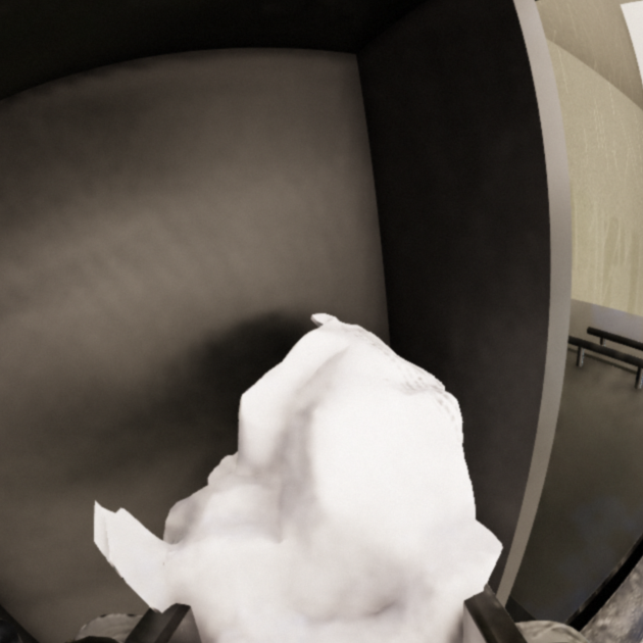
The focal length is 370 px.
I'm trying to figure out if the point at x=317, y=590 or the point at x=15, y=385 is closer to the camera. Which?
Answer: The point at x=317, y=590.
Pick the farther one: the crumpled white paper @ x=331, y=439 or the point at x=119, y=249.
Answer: The point at x=119, y=249.
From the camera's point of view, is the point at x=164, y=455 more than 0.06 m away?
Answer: Yes.
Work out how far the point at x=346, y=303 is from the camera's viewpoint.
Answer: 0.155 m.
